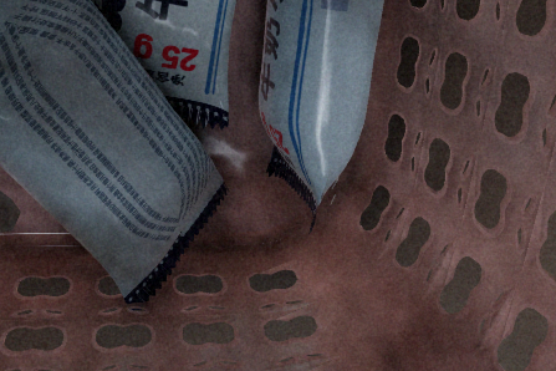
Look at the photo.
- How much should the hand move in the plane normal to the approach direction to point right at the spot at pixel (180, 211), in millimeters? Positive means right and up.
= (-27, -31)
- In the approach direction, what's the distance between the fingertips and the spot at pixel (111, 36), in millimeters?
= 96
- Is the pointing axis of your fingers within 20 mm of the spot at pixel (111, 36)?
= No
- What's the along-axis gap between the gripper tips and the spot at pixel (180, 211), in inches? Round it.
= 4
